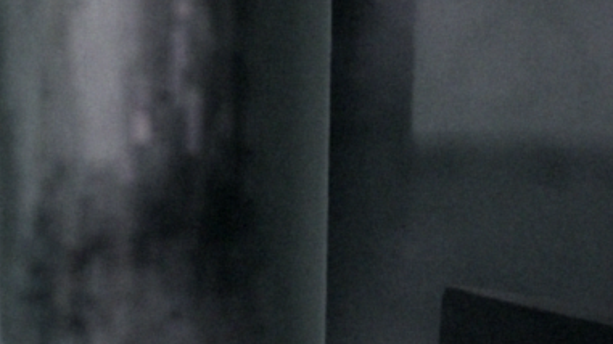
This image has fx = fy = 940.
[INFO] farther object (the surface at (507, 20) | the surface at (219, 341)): The surface at (507, 20).
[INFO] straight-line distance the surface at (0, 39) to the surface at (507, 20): 2.6 inches.
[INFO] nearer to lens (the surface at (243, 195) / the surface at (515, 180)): The surface at (243, 195).
